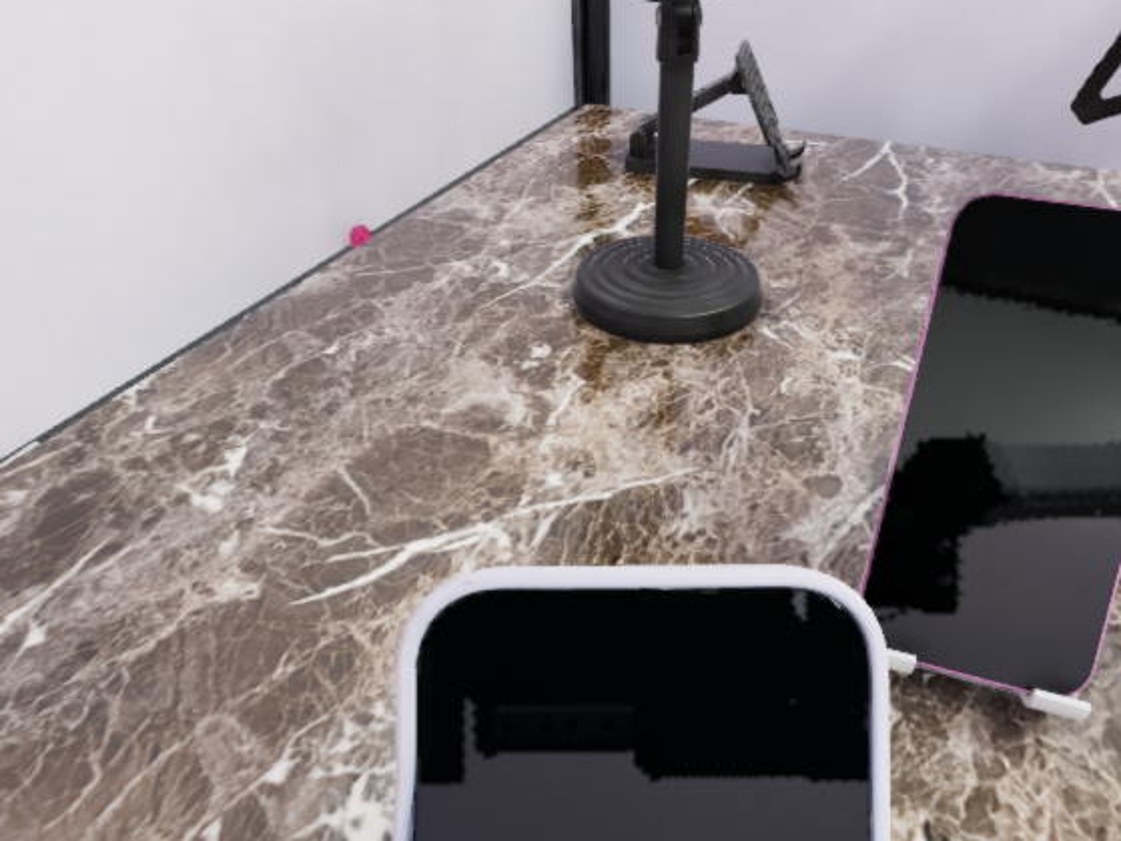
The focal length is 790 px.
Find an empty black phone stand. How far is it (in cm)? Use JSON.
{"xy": [736, 163], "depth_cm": 62.7}
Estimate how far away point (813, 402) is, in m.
0.392
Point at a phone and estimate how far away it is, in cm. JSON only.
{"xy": [1061, 360], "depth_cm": 23.8}
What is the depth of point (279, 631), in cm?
27.7
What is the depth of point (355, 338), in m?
0.430
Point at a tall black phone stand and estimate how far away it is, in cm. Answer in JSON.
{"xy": [674, 294], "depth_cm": 43.5}
